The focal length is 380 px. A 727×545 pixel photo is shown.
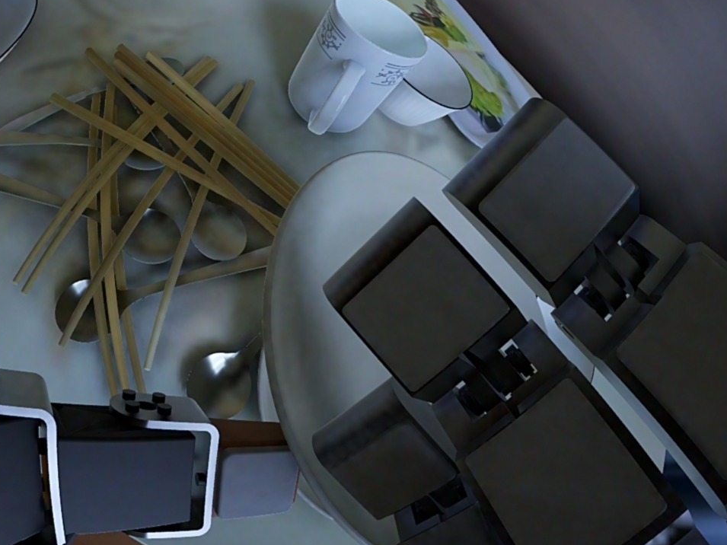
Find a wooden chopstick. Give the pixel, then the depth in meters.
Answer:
(68, 225), 0.164 meters

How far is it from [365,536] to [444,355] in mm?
68

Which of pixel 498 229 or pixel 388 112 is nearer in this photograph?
pixel 498 229

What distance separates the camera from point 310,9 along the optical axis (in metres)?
0.364

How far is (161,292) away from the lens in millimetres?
209

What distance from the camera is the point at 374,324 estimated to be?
7.7 centimetres

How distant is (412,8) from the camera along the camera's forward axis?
0.477 m

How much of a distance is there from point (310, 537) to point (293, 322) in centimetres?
16.9

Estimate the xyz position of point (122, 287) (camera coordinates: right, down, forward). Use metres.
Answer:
(-0.139, 0.009, 0.191)

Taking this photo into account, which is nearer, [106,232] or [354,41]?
[106,232]

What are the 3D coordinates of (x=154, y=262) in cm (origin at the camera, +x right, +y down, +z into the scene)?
(-12.2, -0.6, 20.3)

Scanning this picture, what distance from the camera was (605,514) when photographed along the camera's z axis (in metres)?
0.047

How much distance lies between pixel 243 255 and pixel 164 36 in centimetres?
22.0

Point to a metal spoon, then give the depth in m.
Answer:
(12, 136), 0.163 m

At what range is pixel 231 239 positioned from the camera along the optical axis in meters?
0.238

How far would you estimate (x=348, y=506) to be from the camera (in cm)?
10.4

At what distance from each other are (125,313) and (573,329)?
21.4cm

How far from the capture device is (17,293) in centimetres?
16.0

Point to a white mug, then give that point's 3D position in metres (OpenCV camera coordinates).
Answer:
(372, 30), at (0.009, -0.206, 0.284)

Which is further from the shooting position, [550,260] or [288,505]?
[288,505]
